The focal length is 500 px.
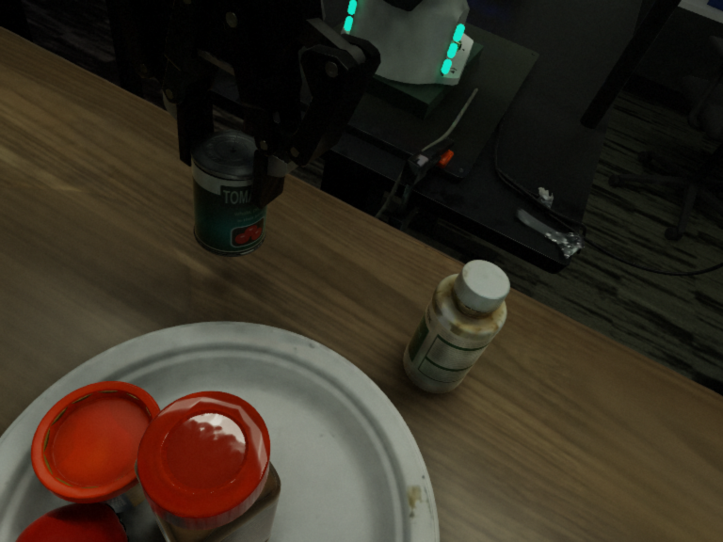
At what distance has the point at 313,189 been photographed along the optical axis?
42.7cm

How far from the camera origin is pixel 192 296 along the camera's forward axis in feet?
1.099

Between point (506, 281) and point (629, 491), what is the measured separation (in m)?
0.160

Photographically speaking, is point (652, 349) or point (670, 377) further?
point (652, 349)

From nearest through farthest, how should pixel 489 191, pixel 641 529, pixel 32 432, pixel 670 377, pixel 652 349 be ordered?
pixel 32 432, pixel 641 529, pixel 670 377, pixel 489 191, pixel 652 349

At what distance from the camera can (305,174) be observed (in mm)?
2087

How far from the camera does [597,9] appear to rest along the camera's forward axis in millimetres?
1171

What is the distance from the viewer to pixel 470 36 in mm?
891

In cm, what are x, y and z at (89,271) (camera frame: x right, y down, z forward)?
(-17.9, 0.0, 33.2)

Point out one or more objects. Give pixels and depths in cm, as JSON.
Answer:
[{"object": "white bottle", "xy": [430, 366], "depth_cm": 30.2}]

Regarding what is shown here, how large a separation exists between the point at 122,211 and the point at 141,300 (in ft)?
0.277

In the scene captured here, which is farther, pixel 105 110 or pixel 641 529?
pixel 105 110

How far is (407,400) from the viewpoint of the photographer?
31.7 cm

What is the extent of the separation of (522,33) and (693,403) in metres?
0.839

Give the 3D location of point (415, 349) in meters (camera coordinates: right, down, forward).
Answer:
(0.033, 0.048, 0.309)

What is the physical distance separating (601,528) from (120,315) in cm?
31.3

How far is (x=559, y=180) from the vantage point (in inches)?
26.88

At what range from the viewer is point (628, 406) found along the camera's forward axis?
34.8 centimetres
